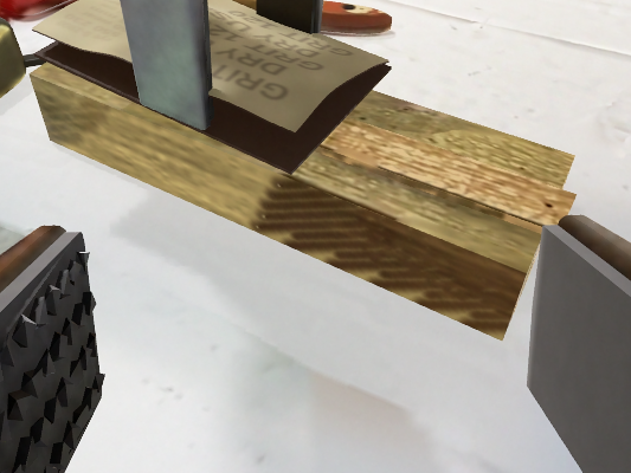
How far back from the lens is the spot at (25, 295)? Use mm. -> It's roughly 68 millimeters from the lens.
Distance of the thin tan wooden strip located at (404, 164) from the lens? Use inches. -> Looks like 9.4 inches.
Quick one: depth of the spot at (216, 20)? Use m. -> Looks like 0.234 meters.
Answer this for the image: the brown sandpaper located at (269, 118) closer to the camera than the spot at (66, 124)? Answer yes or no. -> yes
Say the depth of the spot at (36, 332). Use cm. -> It's 7.1 centimeters away.
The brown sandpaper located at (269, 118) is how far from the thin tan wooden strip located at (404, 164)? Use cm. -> Straight line: 6.3 centimeters.
